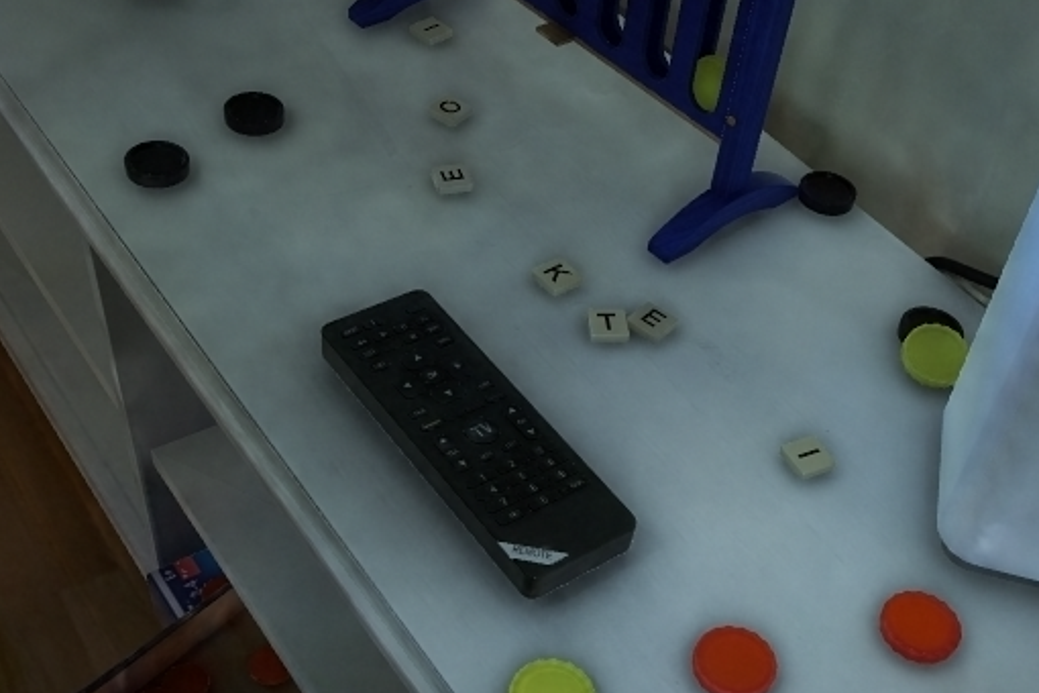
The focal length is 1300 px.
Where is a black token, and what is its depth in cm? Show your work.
Pixel: (163, 166)
Opposite edges: (124, 165), (188, 165)
Apparent size = 188 - 124 = 64 px
Actual size ≈ 3.1 cm
Depth = focal length * actual size / apparent size = 1300 * 3.1 / 64 = 63.0 cm
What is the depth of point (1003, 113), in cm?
67.2
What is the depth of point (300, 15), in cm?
77.4
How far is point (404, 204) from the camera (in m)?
0.667
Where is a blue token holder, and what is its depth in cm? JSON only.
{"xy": [732, 194], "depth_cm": 66.9}
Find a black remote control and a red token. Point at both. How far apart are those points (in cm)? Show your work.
Black remote control: pixel (494, 471), depth ≈ 51.9 cm
Red token: pixel (728, 667), depth ≈ 49.7 cm
Gap across the image ≈ 11.7 cm
Depth gap = 51.9 - 49.7 = 2.2 cm
Distance = sqrt(gap across the image^2 + depth gap^2) = sqrt(11.7^2 + 2.2^2) = 11.9 cm
